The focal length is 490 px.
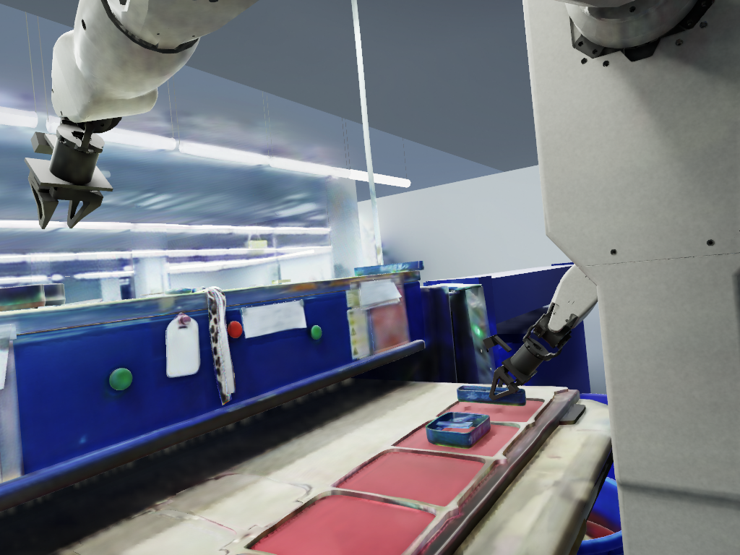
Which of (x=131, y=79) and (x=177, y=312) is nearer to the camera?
(x=131, y=79)

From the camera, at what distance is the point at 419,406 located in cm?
129.4

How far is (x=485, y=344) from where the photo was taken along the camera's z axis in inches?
47.31

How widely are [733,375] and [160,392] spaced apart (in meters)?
0.853

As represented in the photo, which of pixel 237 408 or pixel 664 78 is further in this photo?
pixel 237 408

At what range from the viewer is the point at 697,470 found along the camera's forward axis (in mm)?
607

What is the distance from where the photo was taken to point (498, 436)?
1.039 meters

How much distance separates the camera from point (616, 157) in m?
0.637

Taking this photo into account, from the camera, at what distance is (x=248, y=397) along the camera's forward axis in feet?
3.383

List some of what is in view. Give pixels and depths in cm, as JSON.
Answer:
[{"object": "white paper notice", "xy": [273, 320], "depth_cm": 110.0}, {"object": "paper note", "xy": [371, 293], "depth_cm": 140.9}, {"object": "white hanging tag", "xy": [178, 351], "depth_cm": 89.3}]

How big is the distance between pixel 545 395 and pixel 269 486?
752 mm

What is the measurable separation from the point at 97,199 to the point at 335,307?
0.645 meters

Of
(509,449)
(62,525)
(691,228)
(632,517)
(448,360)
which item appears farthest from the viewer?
(448,360)

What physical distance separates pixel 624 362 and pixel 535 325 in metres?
0.492

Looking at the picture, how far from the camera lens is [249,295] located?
1.048m

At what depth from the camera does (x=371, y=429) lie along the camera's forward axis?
1139mm

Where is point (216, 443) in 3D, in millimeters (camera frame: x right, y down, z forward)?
(-358, 386, 1152)

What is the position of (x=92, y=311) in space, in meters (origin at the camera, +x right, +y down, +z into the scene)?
(-0.439, 0.054, 0.783)
